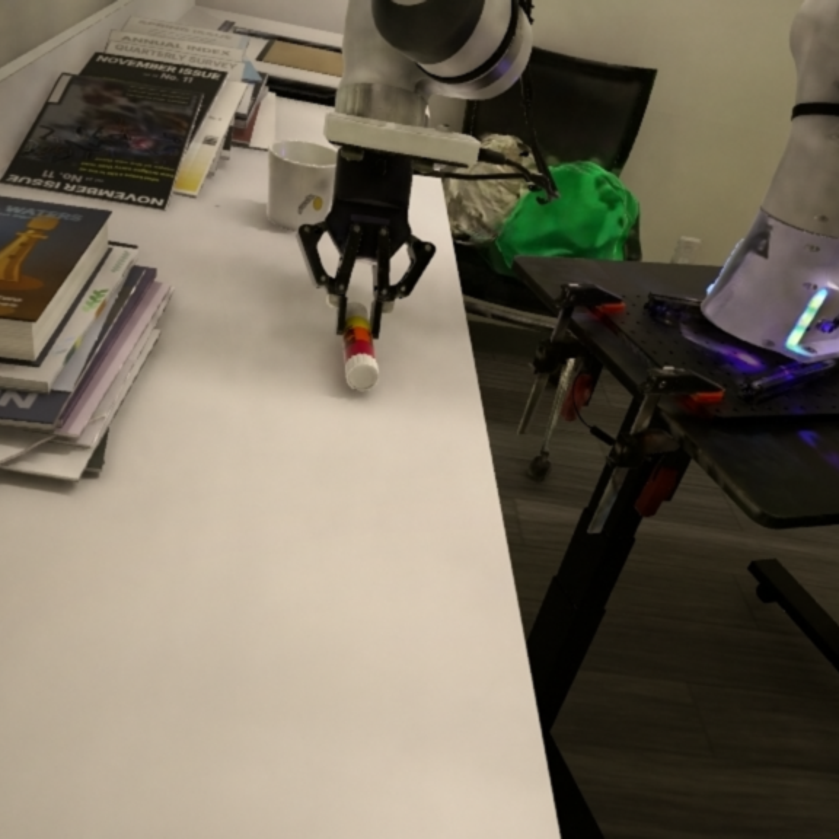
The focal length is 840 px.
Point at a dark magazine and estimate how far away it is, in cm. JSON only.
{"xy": [76, 117], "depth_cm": 111.7}
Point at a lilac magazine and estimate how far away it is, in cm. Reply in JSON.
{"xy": [80, 411], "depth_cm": 62.7}
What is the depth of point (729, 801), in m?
1.494
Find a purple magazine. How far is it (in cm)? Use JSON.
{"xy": [134, 300], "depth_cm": 76.9}
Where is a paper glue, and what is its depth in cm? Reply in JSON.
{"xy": [356, 367], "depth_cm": 74.9}
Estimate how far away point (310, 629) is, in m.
0.531
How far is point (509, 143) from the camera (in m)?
1.948
